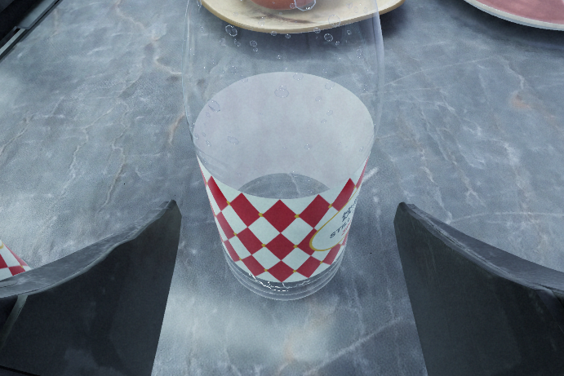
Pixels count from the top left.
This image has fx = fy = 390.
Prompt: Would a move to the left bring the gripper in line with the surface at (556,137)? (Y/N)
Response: N

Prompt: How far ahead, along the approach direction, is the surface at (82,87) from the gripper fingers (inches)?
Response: 6.9 inches

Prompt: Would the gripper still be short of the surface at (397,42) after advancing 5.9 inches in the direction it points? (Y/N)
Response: Y

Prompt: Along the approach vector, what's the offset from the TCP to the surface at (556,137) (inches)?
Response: 4.7 inches

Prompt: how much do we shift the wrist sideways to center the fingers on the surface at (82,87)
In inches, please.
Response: 6.7 inches left

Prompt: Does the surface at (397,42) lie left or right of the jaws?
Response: Right

